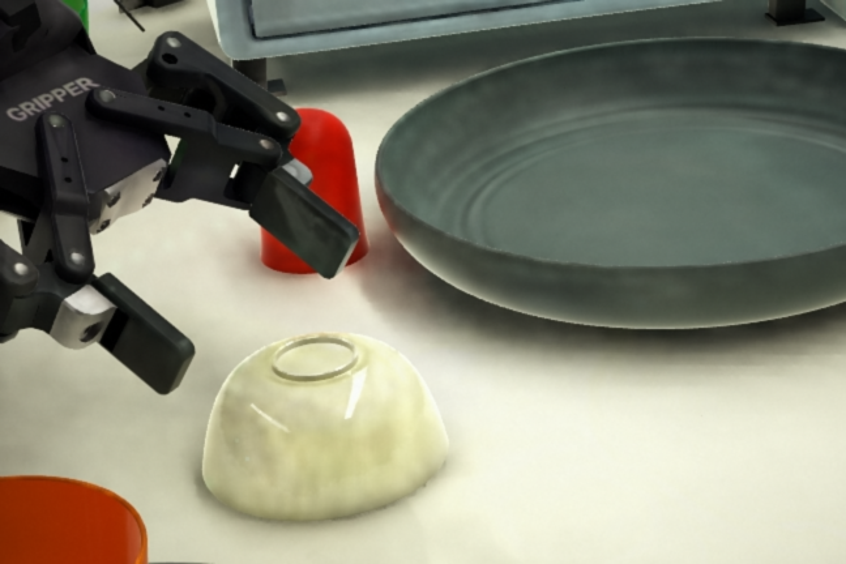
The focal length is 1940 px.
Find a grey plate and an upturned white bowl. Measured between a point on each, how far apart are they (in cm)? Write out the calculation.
Grey plate: at (744, 149), depth ≈ 84.7 cm
Upturned white bowl: at (285, 449), depth ≈ 60.6 cm
Offset in the image plane ≈ 20.6 cm
Depth offset = 84.7 - 60.6 = 24.1 cm
Total distance = √(offset in the image plane² + depth offset²) = √(20.6² + 24.1²) = 31.7 cm
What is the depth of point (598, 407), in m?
0.665
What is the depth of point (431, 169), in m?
0.835
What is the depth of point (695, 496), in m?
0.610
